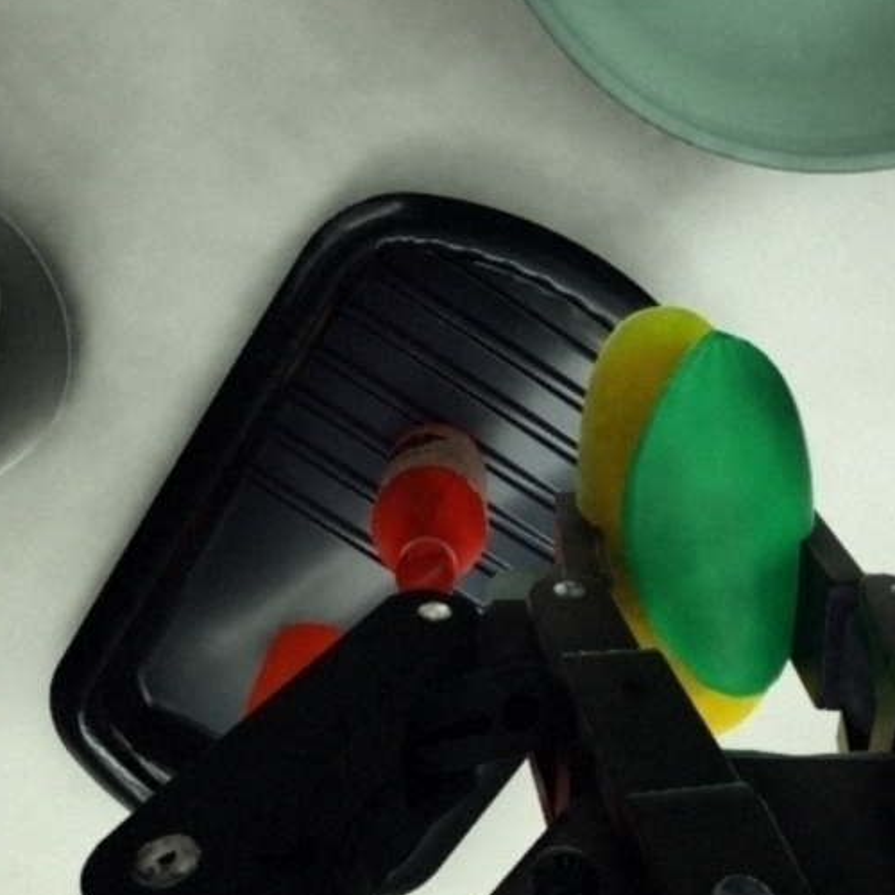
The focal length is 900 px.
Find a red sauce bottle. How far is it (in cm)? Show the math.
Position in the image: (409, 521)
Edge pixels: (372, 507), (486, 507)
Span in the image = 486 − 372 = 114 px
Physical span ≈ 3.2 cm
Distance = focal length × physical span ÷ span in the image = 900 × 3.2 ÷ 114 = 25.3 cm
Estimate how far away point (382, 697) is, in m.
0.102
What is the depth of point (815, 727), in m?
0.346
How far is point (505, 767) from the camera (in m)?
0.316
